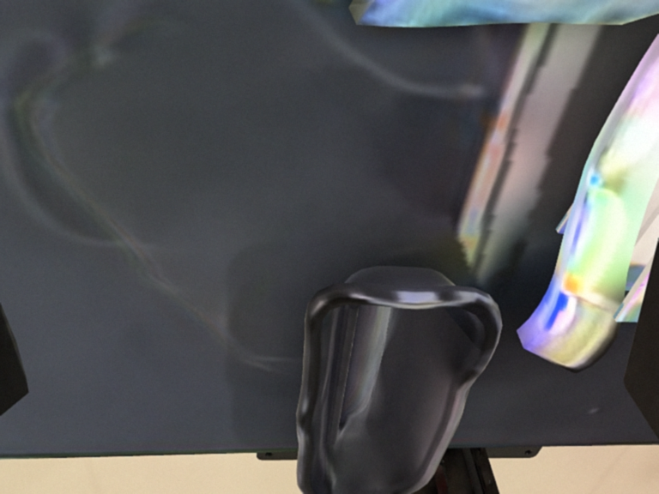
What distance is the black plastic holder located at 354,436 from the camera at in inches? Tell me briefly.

It's roughly 8.8 inches from the lens.

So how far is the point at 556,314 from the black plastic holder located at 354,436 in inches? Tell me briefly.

Estimated: 3.9 inches.

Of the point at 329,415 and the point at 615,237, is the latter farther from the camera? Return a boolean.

False

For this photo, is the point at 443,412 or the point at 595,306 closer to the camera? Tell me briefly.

The point at 595,306 is the nearer one.

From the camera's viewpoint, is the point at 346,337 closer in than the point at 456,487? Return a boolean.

True

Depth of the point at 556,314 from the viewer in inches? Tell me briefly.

Roughly 6.4 inches.

